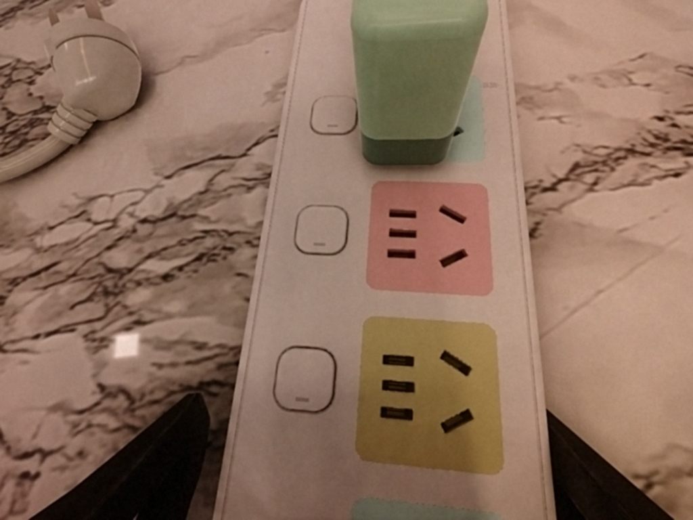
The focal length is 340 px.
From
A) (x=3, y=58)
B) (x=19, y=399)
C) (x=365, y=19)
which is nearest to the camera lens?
(x=365, y=19)

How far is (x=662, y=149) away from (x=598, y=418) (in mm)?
108

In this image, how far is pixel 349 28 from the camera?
0.125m

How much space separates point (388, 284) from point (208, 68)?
5.83 inches

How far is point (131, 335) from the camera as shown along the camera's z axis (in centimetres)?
12.5

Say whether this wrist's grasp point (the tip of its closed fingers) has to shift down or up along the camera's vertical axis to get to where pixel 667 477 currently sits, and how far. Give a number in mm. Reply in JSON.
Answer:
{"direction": "down", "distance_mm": 20}

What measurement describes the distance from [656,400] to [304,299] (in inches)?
4.53

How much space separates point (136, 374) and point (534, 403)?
12.7 centimetres

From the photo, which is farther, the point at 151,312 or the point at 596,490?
the point at 151,312

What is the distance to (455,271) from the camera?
0.303ft

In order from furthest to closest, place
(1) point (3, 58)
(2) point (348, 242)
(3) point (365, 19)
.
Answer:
1. (1) point (3, 58)
2. (2) point (348, 242)
3. (3) point (365, 19)

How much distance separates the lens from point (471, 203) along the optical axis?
99 millimetres

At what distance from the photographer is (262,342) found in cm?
9.0

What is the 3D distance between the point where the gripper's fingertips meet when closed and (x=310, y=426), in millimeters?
20

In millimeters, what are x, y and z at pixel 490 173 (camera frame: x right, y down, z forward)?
(43, -26, 101)

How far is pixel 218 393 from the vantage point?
116 mm

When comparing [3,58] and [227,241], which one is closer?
[227,241]

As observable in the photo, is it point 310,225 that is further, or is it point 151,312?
point 151,312

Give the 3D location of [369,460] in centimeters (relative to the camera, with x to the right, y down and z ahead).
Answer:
(0.5, 4.8, 7.9)

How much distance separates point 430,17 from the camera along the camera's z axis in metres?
0.061

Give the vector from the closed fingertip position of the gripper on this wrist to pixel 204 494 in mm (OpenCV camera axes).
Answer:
(-50, 30, 10)

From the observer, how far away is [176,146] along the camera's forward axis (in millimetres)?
152

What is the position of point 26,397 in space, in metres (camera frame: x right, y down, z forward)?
(-0.115, 0.050, 0.121)

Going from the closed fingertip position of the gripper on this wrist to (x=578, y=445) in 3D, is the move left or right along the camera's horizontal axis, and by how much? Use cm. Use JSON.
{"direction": "right", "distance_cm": 4.8}

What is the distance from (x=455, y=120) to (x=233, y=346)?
4.03 inches

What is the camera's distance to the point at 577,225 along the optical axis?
12.6 cm

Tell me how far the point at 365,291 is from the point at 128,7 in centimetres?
21.5
